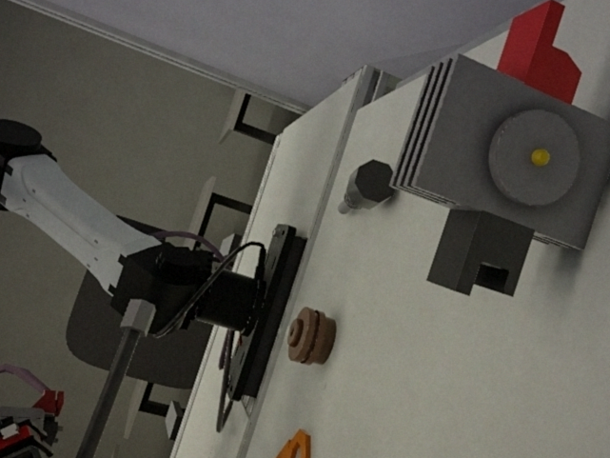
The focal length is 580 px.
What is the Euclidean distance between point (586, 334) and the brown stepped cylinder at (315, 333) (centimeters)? Approx. 27.2 centimetres.
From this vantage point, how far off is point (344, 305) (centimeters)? Approx. 47.5 centimetres.
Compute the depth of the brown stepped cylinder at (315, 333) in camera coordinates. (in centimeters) Approx. 46.5 centimetres.
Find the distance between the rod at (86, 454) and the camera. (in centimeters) Approx. 41.5 centimetres.
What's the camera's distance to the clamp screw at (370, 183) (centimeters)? Approx. 43.7 centimetres.
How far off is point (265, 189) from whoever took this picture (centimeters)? Approx. 101.5 centimetres.
